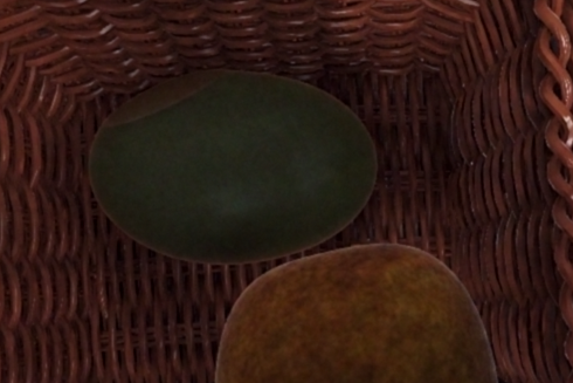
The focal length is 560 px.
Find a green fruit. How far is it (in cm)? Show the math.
Position in the image: (221, 185)
Edges: (88, 166), (377, 166)
Apparent size = 377 − 88 = 289 px
Actual size ≈ 8.0 cm
Depth = focal length × actual size ÷ apparent size = 560 × 8.0 ÷ 289 = 15.5 cm
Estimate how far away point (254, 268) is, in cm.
19.2
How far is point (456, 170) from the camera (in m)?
0.19
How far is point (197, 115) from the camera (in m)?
0.15
